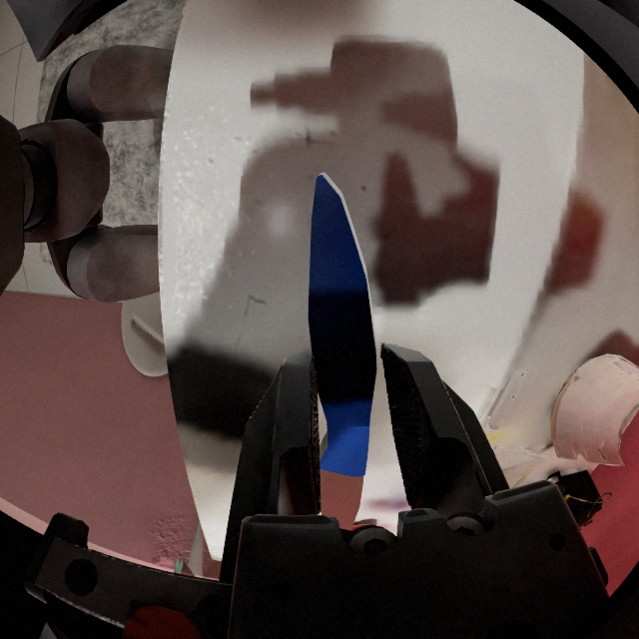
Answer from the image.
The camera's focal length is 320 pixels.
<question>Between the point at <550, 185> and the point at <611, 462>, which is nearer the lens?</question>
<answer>the point at <550, 185></answer>
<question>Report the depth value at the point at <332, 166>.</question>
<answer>about 0.137 m</answer>
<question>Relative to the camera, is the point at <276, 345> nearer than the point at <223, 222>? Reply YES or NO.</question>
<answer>NO</answer>
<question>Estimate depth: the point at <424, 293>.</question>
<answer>about 0.166 m</answer>
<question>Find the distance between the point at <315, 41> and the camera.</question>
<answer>about 0.108 m</answer>
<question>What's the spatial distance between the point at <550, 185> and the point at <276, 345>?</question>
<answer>about 0.183 m</answer>
